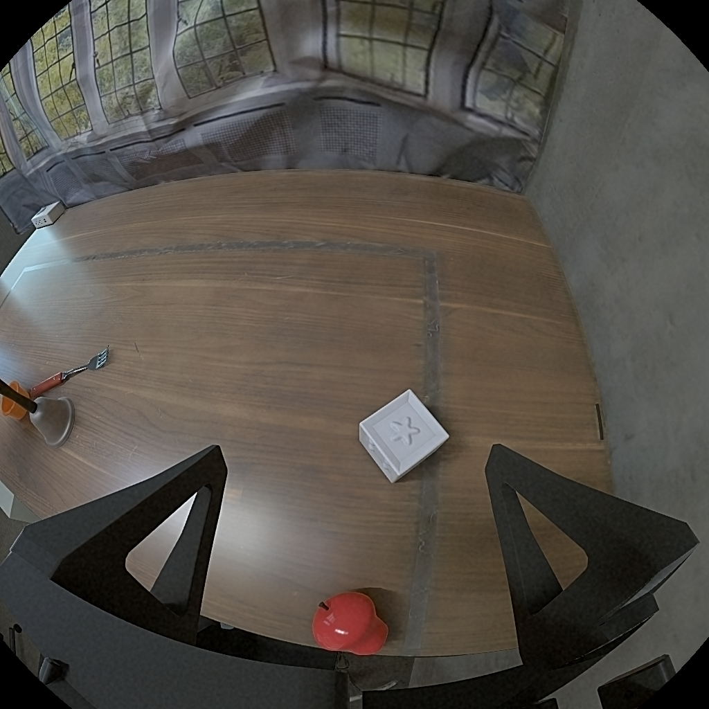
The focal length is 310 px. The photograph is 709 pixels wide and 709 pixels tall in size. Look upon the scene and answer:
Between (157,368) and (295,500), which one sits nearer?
(295,500)

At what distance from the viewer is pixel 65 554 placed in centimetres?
3.1

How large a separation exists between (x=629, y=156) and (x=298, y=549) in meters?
0.580

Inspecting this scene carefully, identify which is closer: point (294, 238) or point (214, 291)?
point (214, 291)

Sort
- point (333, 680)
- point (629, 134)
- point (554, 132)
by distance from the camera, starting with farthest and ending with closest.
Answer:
point (554, 132)
point (629, 134)
point (333, 680)

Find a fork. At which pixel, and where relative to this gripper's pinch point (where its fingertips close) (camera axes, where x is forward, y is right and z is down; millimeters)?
(56, 379), offset (209, -447, -2)

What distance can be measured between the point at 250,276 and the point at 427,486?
0.344 metres

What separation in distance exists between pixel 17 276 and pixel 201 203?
0.643m

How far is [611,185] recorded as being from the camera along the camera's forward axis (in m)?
0.276

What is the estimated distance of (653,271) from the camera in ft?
0.717

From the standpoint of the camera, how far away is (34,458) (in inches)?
10.32

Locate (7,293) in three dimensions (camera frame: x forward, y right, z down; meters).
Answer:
(0.455, -0.946, -0.167)

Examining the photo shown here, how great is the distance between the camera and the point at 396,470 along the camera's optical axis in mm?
228

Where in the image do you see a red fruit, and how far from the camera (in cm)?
(352, 612), 17.5 cm

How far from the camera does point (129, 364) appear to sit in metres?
0.339

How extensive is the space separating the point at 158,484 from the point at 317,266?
38.0 centimetres

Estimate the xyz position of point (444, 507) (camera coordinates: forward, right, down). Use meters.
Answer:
(0.258, 0.083, 0.142)

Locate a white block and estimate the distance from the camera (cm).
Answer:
(397, 424), 24.8 cm

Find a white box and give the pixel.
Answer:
(55, 210)

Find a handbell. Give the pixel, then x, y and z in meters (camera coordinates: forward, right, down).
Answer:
[56, 422], at (0.270, -0.391, 0.089)

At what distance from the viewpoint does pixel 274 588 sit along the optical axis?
22.0 cm

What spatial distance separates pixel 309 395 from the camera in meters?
0.319
